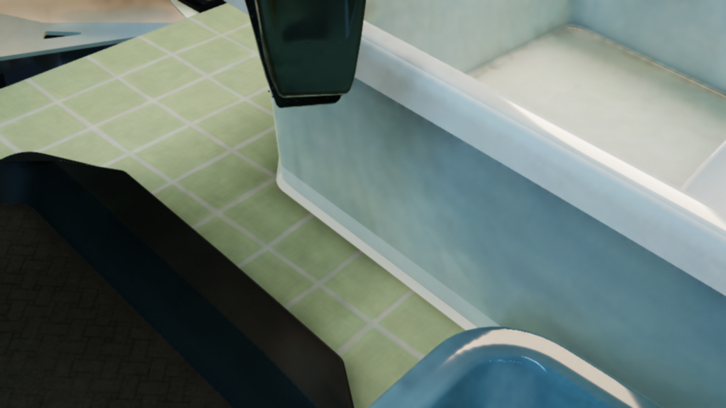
farther from camera: the spot at 93,382 or the spot at 443,75? Use a full sentence. -> Comparing the spot at 93,382 with the spot at 443,75, the object at greater depth is the spot at 93,382.
what's the real distance the spot at 443,75 to the spot at 574,239
Use a full sentence. -> Going straight from the spot at 443,75 to the spot at 574,239 covers 8.5 cm.
How far away does the spot at 166,168 sit from the point where this was shot? Use a full sentence. -> From where the picture was taken, the spot at 166,168 is about 48.3 cm away.
How far does the spot at 27,8 lie from the point of view of this shot? Use a full sentence. -> Seen from the camera, the spot at 27,8 lies at a depth of 63.2 cm.
how much deeper in the frame is the spot at 574,239 than the spot at 436,370
Use a full sentence. -> Taking the spot at 436,370 as the reference, the spot at 574,239 is farther away by 5.0 cm.
What's the distance to the spot at 701,307 from the camera position? Use a full sentence. -> The picture puts the spot at 701,307 at a depth of 28.7 cm.
